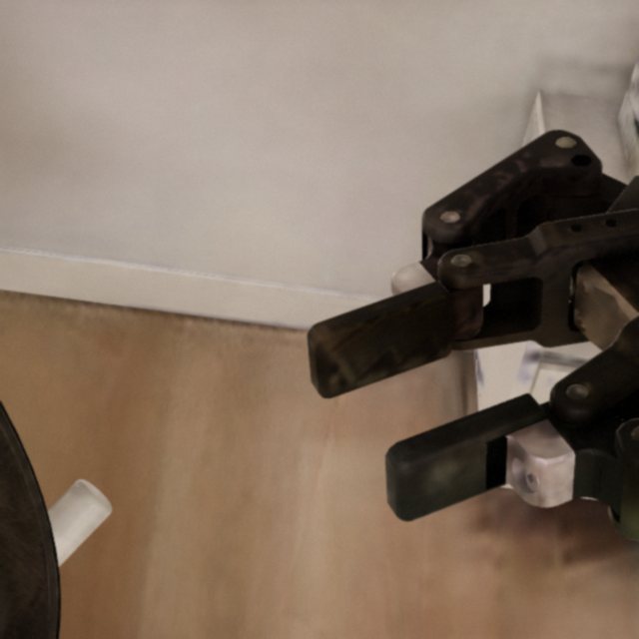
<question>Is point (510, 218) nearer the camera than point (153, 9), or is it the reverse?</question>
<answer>point (510, 218)</answer>
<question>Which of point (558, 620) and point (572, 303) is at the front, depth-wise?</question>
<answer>point (572, 303)</answer>
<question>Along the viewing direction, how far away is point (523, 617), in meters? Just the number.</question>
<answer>2.16</answer>
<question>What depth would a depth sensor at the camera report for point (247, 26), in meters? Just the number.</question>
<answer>2.19</answer>
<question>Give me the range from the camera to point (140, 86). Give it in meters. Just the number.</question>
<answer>2.27</answer>
